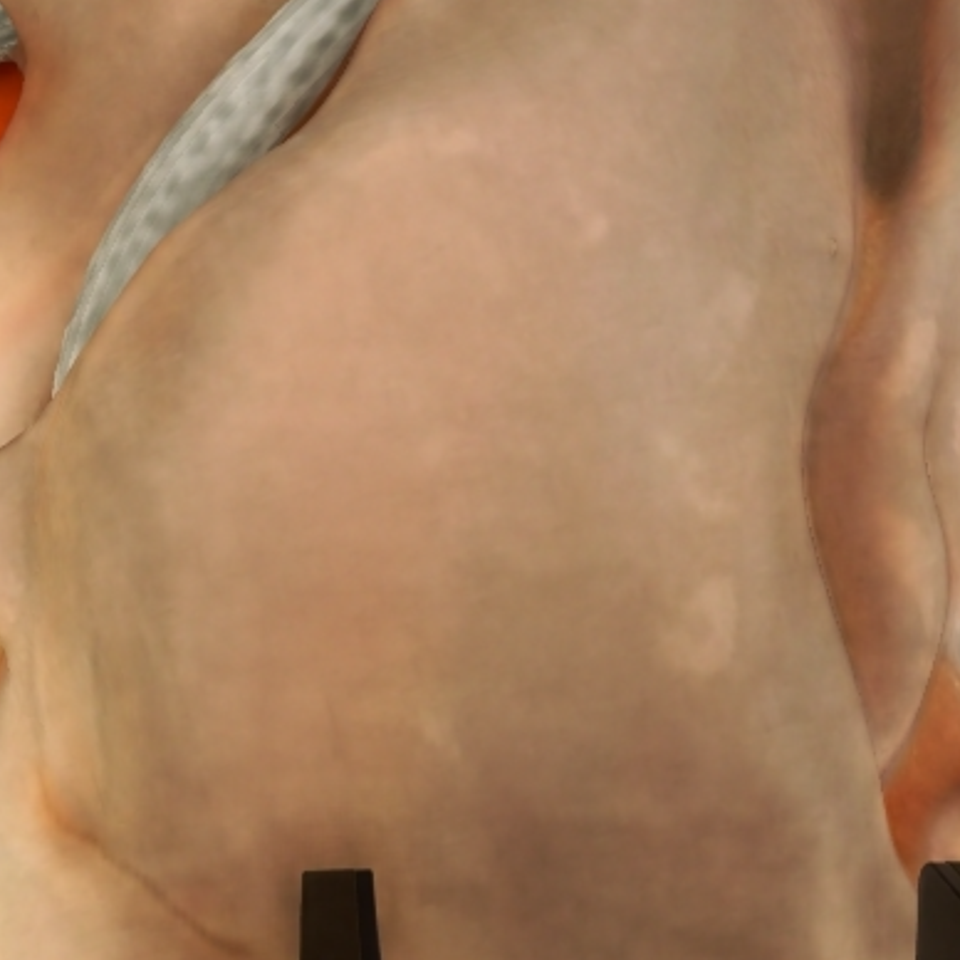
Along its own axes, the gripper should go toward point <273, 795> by 3.7 cm to the left and 1.3 cm up.
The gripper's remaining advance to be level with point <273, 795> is 0.7 cm.
